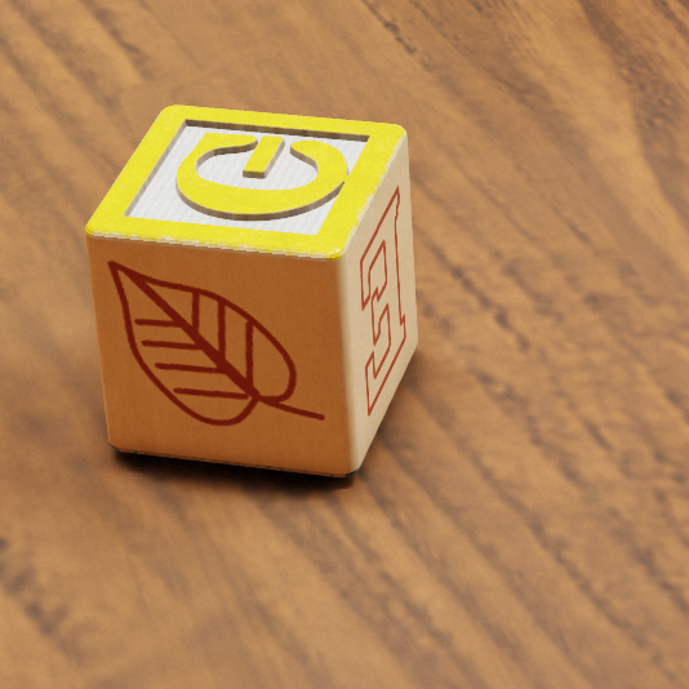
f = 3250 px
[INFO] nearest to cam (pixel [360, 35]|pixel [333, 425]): Pixel [333, 425].
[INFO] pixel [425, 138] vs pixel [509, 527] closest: Pixel [509, 527].
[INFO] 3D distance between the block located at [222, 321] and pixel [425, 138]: 8.2 cm.
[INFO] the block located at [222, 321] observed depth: 35.8 cm.
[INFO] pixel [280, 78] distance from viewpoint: 44.9 cm.
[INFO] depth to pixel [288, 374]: 36.0 cm.
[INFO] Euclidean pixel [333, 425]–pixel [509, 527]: 2.3 cm.
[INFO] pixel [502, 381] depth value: 38.3 cm.
